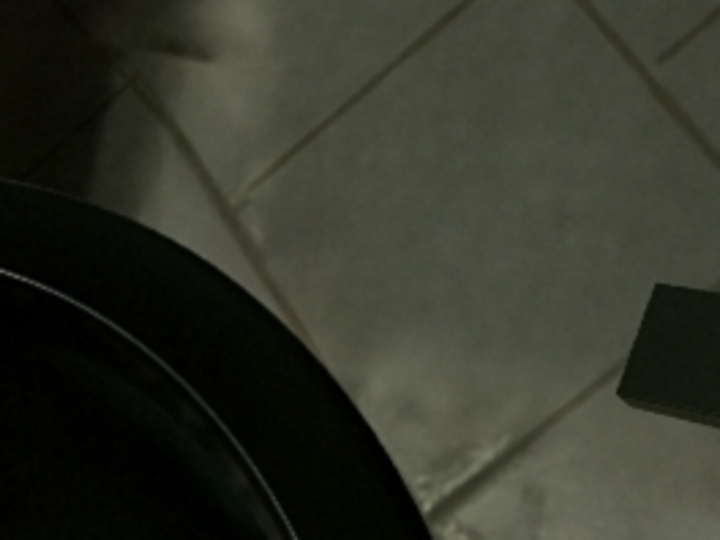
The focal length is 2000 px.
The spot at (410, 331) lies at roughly 1.38 m from the camera.
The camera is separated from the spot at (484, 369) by 1.34 m.
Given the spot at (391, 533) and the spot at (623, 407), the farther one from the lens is the spot at (623, 407).
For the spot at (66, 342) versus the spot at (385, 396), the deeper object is the spot at (385, 396).
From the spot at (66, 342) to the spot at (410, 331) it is 1.18 m.
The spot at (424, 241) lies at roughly 1.40 m from the camera.
